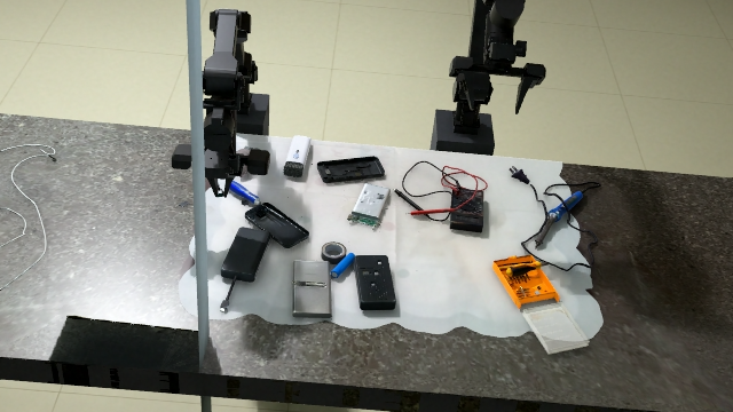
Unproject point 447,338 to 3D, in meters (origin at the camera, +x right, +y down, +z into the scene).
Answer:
(0.151, 0.247, 1.795)

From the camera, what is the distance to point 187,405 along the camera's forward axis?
2566 mm

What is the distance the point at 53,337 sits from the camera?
1717 millimetres

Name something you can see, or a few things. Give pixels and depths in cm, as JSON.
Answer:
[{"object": "blue screwdriver", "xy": [238, 189], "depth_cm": 206.6}, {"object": "plastic container", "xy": [567, 333], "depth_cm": 182.7}, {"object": "black power bank", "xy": [245, 245], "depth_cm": 192.1}, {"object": "grey metal power bank", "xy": [307, 304], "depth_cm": 181.4}, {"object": "soldering iron", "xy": [556, 213], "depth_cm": 208.3}, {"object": "silver pouch battery", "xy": [369, 207], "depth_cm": 206.6}]

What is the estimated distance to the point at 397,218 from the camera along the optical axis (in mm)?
2065

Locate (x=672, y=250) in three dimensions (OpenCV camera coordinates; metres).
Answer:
(0.655, 0.094, 2.056)

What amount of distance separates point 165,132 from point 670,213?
1.171 metres

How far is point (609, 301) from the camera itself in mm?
1911

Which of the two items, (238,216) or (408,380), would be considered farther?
(238,216)

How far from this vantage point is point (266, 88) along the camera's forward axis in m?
3.857

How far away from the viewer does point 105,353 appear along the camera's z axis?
169.8 cm

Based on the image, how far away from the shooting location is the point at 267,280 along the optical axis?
1.877 meters

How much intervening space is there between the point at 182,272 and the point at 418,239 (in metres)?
0.491

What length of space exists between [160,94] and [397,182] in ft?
6.098

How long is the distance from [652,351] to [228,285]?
815mm

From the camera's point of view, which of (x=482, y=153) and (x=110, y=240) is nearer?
(x=110, y=240)

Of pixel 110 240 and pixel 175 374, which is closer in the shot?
pixel 175 374

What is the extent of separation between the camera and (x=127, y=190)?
6.774ft
